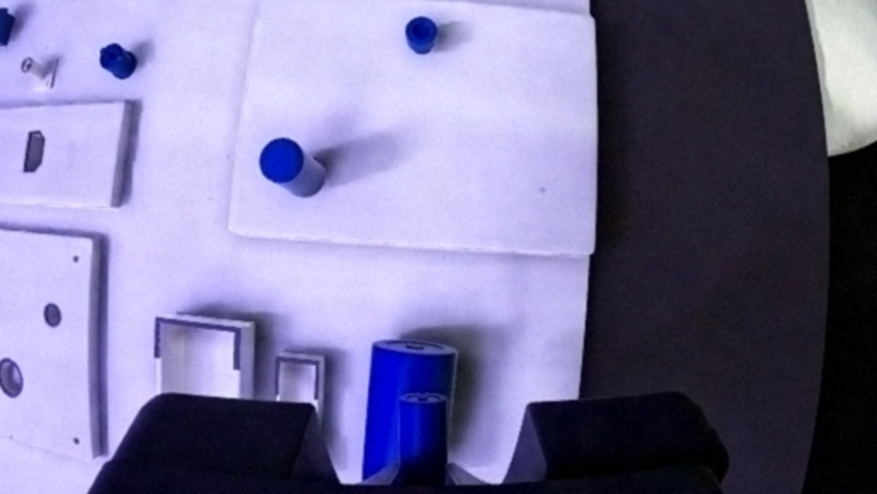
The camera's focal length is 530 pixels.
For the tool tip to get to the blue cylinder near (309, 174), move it 4 cm left, 7 cm up and 7 cm forward.
